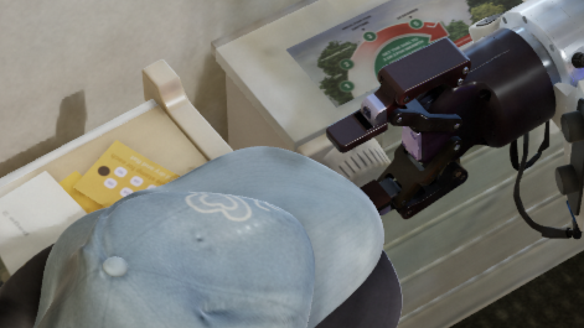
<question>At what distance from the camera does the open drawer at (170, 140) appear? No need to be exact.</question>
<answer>In camera coordinates, the open drawer at (170, 140) has a depth of 1.19 m.</answer>
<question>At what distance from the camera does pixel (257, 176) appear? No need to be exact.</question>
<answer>In camera coordinates, pixel (257, 176) has a depth of 1.11 m.</answer>
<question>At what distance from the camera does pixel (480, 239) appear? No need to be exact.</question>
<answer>In camera coordinates, pixel (480, 239) has a depth of 1.61 m.</answer>
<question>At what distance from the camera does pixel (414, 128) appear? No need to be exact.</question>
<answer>In camera coordinates, pixel (414, 128) has a depth of 1.09 m.</answer>
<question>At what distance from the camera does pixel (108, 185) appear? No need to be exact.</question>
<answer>In camera coordinates, pixel (108, 185) has a depth of 1.16 m.</answer>
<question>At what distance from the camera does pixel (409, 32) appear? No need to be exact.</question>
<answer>In camera coordinates, pixel (409, 32) has a depth of 1.37 m.</answer>
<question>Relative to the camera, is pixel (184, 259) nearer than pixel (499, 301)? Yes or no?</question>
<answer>yes</answer>
